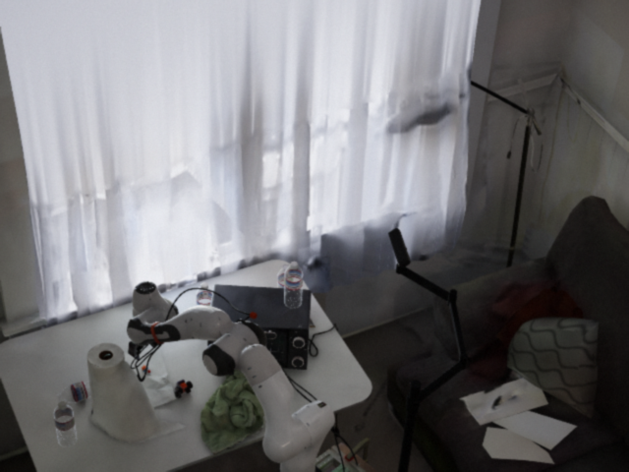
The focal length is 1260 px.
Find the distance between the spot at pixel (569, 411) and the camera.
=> About 16.0 ft from the camera.
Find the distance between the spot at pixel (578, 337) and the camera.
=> About 15.8 ft from the camera.
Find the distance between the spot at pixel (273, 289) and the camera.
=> About 15.0 ft from the camera.
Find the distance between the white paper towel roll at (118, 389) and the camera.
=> About 13.8 ft from the camera.
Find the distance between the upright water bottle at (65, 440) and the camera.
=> About 13.8 ft from the camera.
